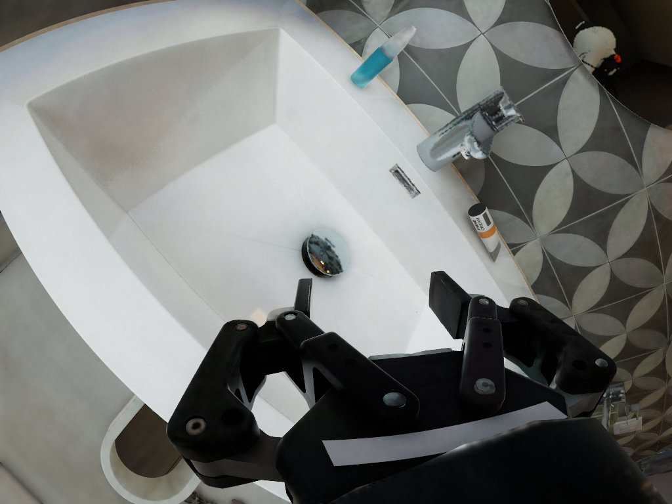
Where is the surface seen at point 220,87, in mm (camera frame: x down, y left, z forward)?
(-193, 136, 303)

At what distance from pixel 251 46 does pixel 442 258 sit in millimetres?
402

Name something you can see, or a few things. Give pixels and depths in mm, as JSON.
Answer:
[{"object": "faucet handle", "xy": [501, 114], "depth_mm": 311}, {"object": "teal tapered cylinder", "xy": [363, 75], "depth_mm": 362}]

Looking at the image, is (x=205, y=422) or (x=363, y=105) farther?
(x=363, y=105)

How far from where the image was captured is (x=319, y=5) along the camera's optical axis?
39.1 centimetres

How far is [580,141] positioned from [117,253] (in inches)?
21.85

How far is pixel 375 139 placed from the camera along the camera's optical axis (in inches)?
15.06

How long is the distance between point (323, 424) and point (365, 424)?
0.010 metres

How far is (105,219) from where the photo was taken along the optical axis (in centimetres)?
17.1

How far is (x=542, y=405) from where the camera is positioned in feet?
0.205

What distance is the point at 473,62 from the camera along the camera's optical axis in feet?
1.151

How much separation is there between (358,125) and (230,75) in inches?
7.03

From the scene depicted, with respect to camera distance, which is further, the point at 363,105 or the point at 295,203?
the point at 295,203

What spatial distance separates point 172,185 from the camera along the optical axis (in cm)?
30.4

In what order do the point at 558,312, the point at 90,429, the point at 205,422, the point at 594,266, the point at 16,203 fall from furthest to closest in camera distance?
1. the point at 558,312
2. the point at 594,266
3. the point at 90,429
4. the point at 16,203
5. the point at 205,422

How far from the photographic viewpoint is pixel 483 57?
13.32 inches

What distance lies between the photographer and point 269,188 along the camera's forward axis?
39.0 centimetres

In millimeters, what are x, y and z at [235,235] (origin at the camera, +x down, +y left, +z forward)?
(-19, 116, 338)
